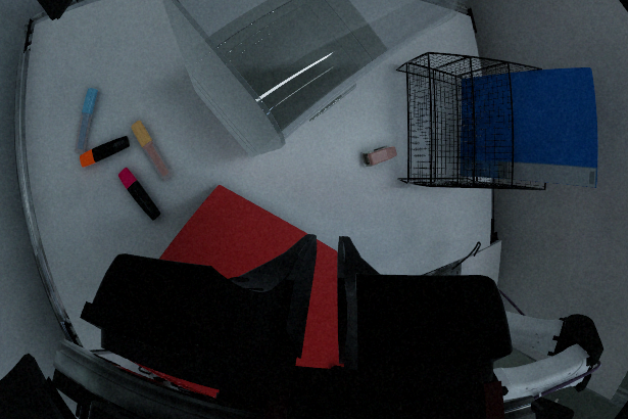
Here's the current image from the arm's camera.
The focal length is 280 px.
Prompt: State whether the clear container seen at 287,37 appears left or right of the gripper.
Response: left

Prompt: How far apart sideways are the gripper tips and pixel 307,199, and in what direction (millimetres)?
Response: left 67

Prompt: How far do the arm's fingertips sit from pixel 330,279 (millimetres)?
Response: 281

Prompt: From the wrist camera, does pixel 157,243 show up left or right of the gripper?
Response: left

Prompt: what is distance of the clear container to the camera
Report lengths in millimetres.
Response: 161

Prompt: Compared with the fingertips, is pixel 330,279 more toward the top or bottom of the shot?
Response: bottom

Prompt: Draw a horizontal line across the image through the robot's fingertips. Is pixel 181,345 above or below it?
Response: below

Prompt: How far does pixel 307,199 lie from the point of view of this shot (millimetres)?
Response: 518

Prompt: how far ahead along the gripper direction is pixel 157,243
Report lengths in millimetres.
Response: 123

